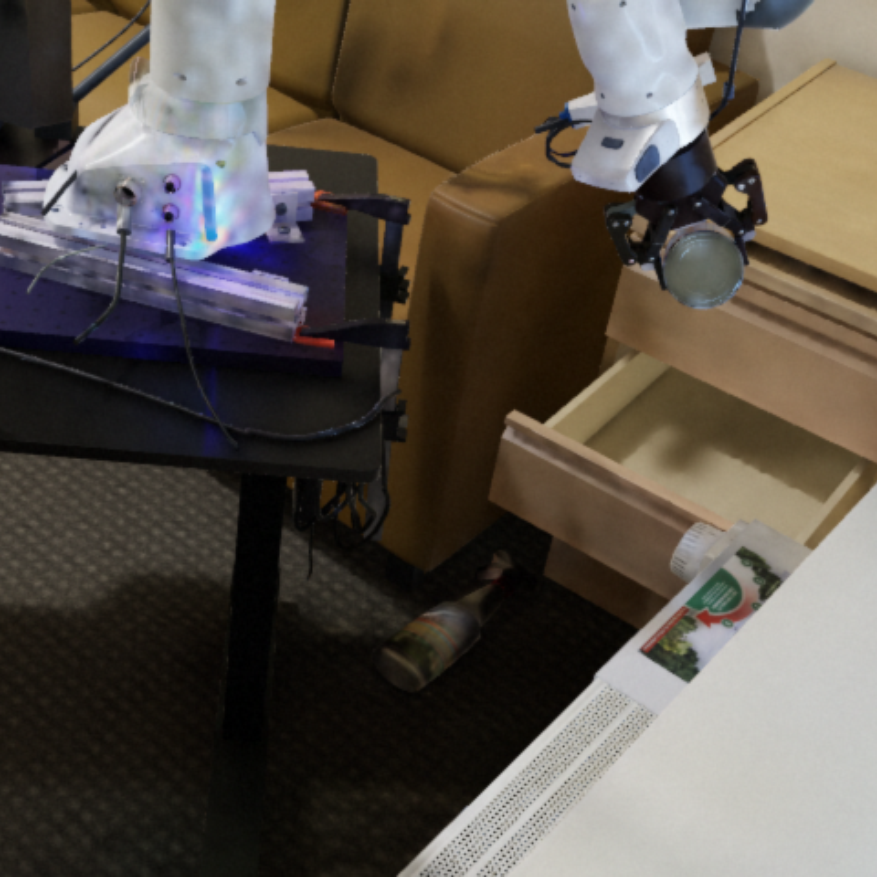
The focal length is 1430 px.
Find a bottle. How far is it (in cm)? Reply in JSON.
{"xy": [443, 636], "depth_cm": 204.5}
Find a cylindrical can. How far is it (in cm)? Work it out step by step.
Location: (693, 273)
Opposite edges: (663, 265), (743, 265)
Size in pixels = 743 - 663 = 80 px
Physical size ≈ 7.2 cm
Depth = focal length * physical size / size in pixels = 1430 * 7.2 / 80 = 128.7 cm
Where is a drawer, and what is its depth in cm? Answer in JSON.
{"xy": [815, 391], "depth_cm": 169.7}
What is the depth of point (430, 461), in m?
1.93
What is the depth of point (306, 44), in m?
2.48
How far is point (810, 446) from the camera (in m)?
1.90
